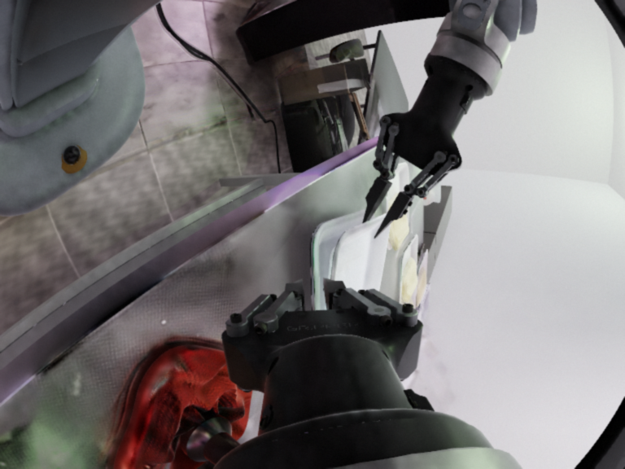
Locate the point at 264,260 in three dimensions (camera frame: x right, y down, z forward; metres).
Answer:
(-0.041, 0.022, 0.229)

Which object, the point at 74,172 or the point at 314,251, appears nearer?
the point at 314,251

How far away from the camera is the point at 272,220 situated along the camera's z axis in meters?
0.232

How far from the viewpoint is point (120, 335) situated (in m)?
0.127

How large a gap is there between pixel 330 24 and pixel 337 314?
1.175 metres

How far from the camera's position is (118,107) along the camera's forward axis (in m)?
0.472

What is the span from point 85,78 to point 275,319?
1.903ft

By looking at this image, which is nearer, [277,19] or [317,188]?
[317,188]

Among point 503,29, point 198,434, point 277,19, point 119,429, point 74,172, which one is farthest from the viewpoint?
point 277,19

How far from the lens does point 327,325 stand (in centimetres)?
12.3

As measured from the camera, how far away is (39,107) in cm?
27.6

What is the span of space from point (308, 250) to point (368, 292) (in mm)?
140

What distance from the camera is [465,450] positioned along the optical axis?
0.027m

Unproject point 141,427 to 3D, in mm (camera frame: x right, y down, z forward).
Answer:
(-104, 117, 115)

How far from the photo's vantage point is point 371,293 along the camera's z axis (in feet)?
0.474

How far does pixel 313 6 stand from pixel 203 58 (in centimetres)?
50.2

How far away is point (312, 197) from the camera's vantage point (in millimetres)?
280
